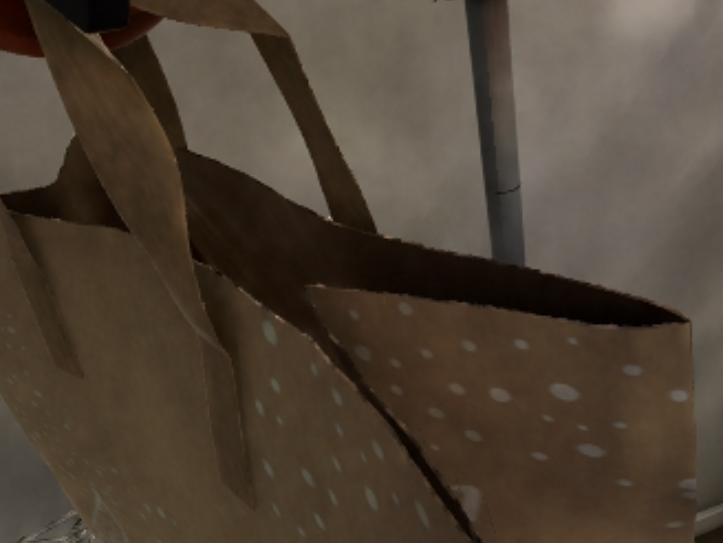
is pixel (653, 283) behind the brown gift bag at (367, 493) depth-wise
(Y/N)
Y
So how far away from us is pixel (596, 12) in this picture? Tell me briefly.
The estimated depth of pixel (596, 12) from the camera is 56.1 cm.
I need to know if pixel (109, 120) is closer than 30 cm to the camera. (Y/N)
Y
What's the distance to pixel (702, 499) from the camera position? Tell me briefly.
The distance from the camera to pixel (702, 499) is 129.3 cm.
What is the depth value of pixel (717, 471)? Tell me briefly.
The camera is separated from pixel (717, 471) by 123.4 cm.
